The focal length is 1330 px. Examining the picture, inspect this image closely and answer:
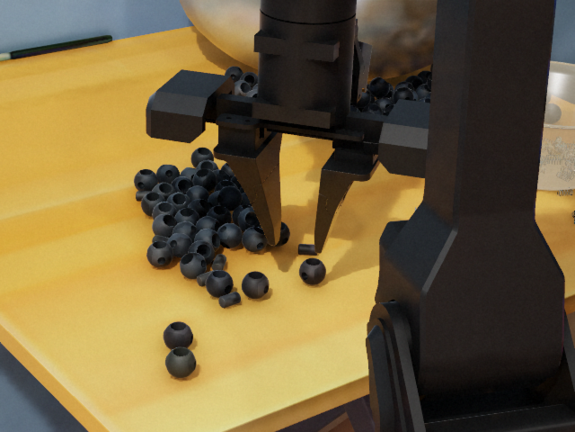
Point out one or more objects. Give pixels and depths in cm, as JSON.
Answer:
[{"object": "black bead", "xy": [313, 273], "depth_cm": 86.6}, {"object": "thin black rod", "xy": [20, 52], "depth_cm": 122.8}]

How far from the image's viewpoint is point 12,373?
1.367 m

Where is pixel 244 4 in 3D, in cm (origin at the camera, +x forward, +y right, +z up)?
(111.0, -3.6, 17.7)

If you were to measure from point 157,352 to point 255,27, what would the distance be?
400mm

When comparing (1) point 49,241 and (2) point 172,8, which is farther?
(2) point 172,8

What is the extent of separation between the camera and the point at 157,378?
30.33 inches

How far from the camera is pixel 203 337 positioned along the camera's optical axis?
813 millimetres

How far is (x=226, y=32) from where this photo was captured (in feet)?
3.733

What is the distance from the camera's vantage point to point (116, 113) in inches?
44.27

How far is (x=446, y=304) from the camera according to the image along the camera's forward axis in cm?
56.6

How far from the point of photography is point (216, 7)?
1.132 metres

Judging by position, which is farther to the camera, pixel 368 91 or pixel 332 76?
pixel 368 91

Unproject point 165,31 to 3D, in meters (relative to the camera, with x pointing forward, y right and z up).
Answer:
(1.320, -0.121, 0.183)

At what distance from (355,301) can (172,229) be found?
14.2 centimetres

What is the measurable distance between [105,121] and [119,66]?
0.134 metres

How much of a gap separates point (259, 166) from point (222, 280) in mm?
83

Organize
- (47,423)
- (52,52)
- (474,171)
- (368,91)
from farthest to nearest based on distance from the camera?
1. (47,423)
2. (52,52)
3. (368,91)
4. (474,171)

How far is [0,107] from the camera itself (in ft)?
3.688
